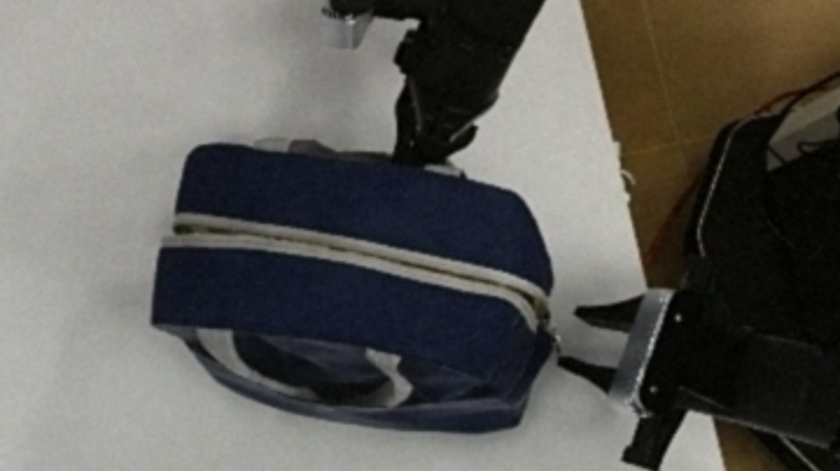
How far off is the lunch bag near (292,327) from whoever took this picture (centimeters)?
=> 60.6 centimeters
Would you say the lunch bag near (292,327) is wider than 60 centimeters?
=> no
